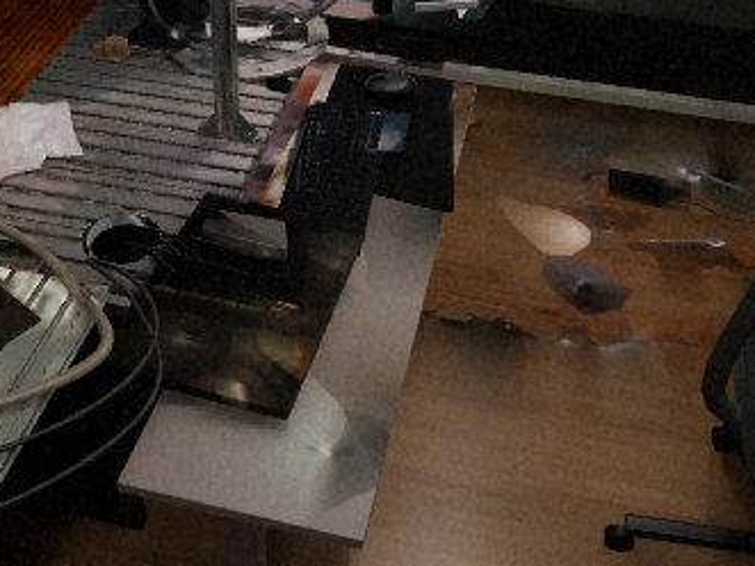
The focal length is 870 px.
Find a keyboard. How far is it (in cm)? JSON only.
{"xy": [322, 170], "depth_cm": 127.9}
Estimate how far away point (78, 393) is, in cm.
131.2
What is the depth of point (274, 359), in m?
0.983
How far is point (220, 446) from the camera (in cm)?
93.5
